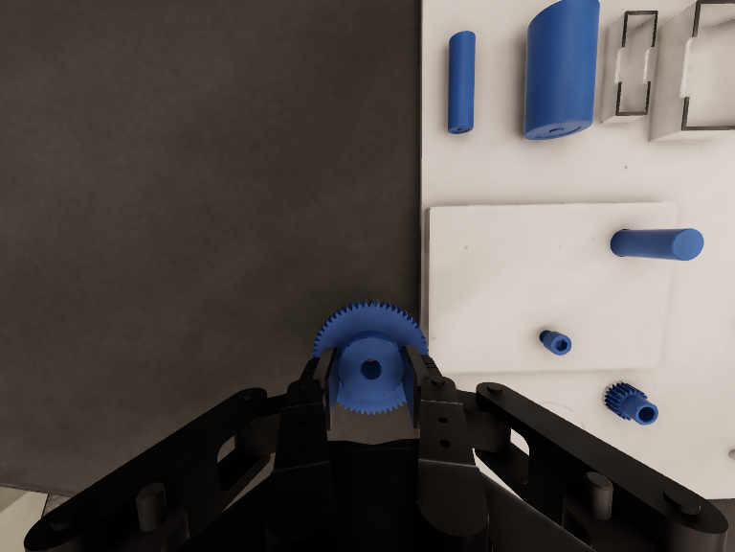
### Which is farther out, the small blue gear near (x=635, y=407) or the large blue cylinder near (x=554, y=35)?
The small blue gear

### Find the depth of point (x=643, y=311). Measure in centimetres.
Approx. 18.6 centimeters

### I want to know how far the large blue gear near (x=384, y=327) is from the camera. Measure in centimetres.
Approx. 15.4 centimeters

